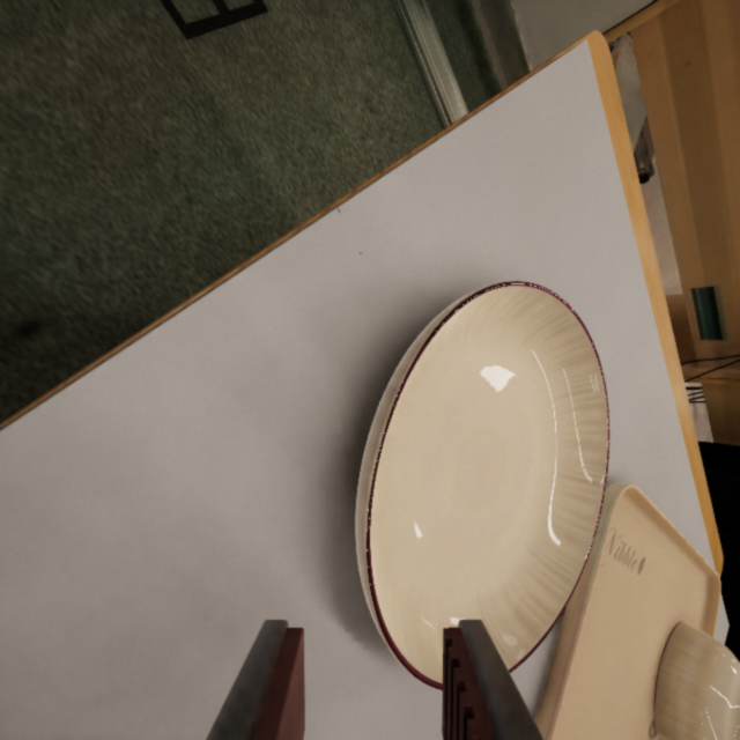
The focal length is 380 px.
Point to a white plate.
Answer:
(475, 533)

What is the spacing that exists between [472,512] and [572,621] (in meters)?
0.149

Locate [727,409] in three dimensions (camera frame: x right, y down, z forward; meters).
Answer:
(1.382, 0.154, 1.476)

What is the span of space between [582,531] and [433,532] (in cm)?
11.1

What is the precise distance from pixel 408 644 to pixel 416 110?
1.144 m

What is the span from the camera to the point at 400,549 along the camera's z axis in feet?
0.542

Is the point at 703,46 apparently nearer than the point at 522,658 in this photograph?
No

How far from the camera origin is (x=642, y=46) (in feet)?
3.284

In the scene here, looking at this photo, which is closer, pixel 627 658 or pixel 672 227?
pixel 627 658

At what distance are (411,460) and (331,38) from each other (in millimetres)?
1014

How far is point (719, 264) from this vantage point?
1.194 m

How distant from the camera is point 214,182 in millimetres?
703

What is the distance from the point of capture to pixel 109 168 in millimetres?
609

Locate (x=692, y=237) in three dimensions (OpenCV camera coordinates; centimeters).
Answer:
(100.8, -41.4, 119.7)

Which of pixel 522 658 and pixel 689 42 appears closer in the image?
pixel 522 658

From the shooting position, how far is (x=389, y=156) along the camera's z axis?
937mm

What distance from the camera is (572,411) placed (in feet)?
0.765

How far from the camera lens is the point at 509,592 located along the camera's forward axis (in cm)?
20.8
